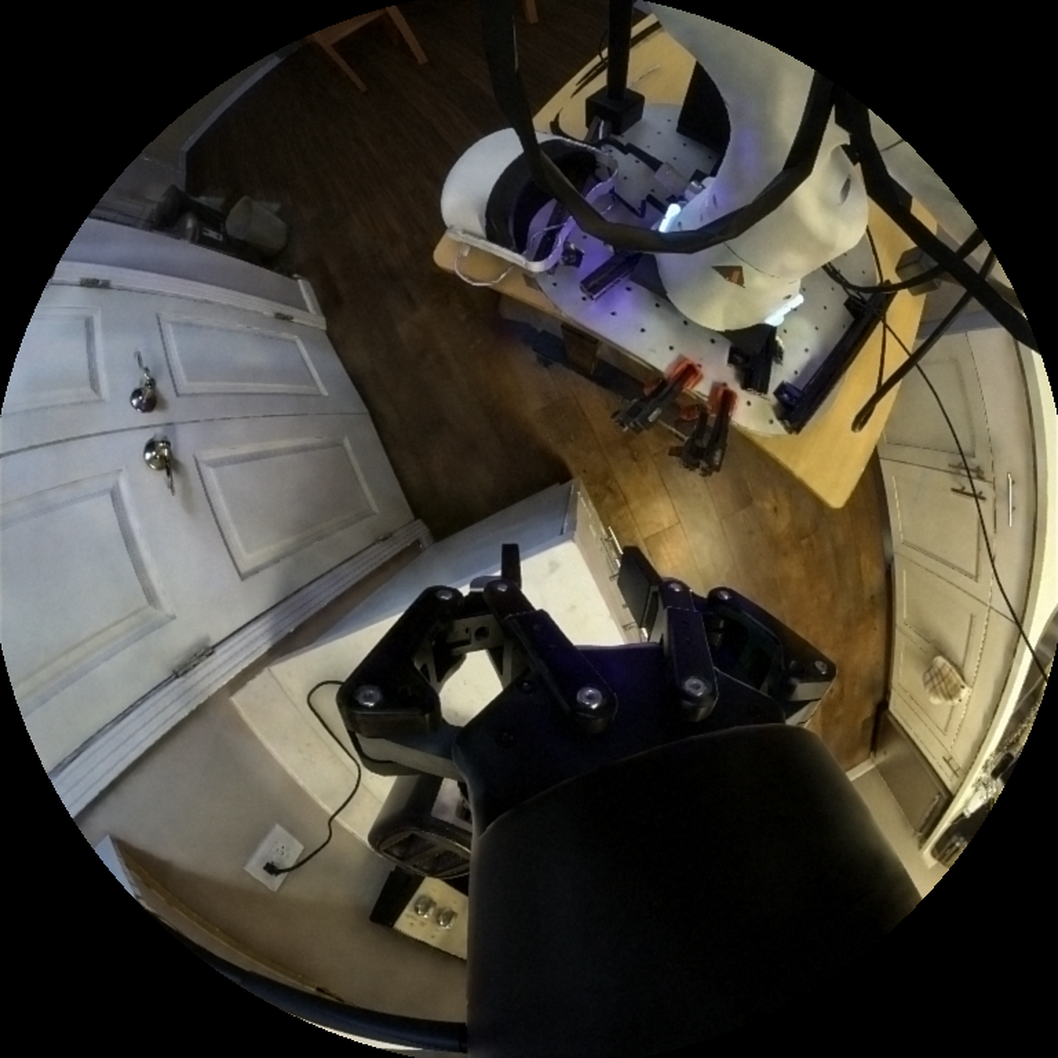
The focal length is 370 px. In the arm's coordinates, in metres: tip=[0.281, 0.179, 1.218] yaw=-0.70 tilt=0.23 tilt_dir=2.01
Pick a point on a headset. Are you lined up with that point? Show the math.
Headset: at (484, 185)
Going straight down, the gripper lands at: (581, 449)
Offset right in the image ≈ -0.114 m
Offset up in the image ≈ 0.348 m
Image right, in the arm's axes = (cos(yaw), sin(yaw)) = (cos(-0.70), sin(-0.70)) = (0.765, -0.644)
Image up, in the arm's axes = (-sin(yaw), cos(yaw)) = (0.644, 0.765)
Move = offset right × image right + offset up × image up = -0.114 × (0.765, -0.644) + 0.348 × (0.644, 0.765) = (0.137, 0.340) m
Goal = tip + move = (0.281, 0.179) + (0.137, 0.340) = (0.418, 0.519) m
Length of the move = √(0.137² + 0.340²) = 0.367 m
Lined up (within 0.02 m)? 0.367 ≥ 0.02, so no
